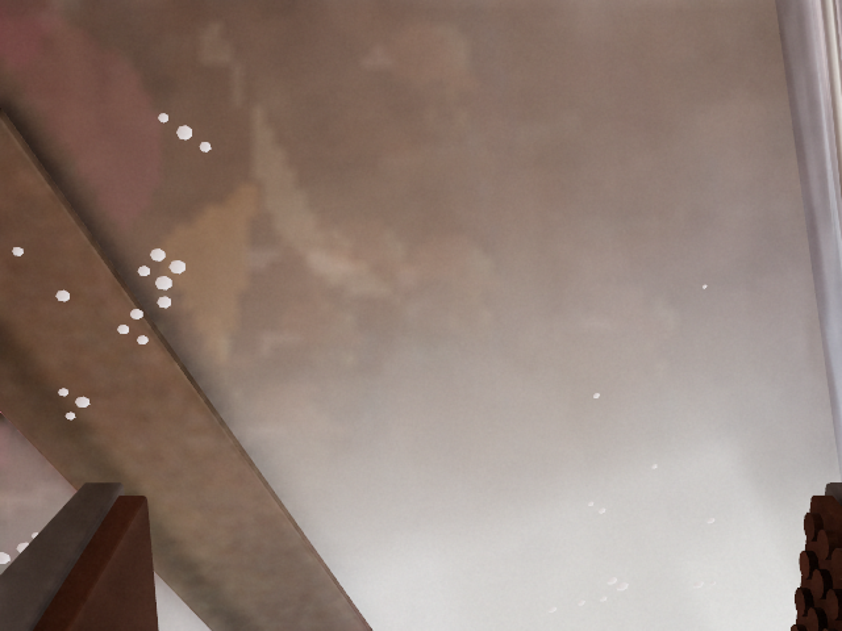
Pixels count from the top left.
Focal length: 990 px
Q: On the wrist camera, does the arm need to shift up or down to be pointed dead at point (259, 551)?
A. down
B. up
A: A
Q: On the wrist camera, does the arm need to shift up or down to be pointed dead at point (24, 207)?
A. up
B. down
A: A
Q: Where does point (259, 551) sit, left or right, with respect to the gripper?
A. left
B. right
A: A
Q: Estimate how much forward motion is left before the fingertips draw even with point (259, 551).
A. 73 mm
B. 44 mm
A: B
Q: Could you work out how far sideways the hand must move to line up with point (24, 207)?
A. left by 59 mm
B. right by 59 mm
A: A
